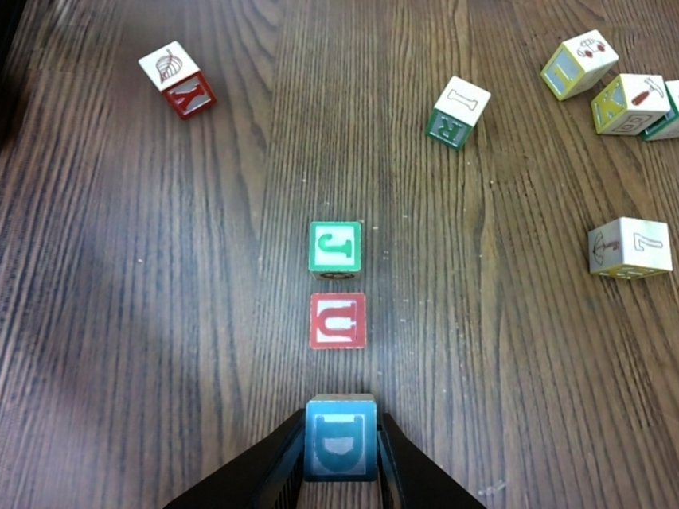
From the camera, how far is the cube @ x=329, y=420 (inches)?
The cube @ x=329, y=420 sits about 5.3 inches away.

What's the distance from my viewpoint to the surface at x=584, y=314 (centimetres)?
It's roughly 20.0 centimetres from the lens.

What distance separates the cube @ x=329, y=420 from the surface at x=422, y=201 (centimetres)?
~15.3 centimetres

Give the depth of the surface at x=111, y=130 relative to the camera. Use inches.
9.8 inches.

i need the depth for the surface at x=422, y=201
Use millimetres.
That's 225 millimetres.

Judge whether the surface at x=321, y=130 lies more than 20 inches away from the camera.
nope

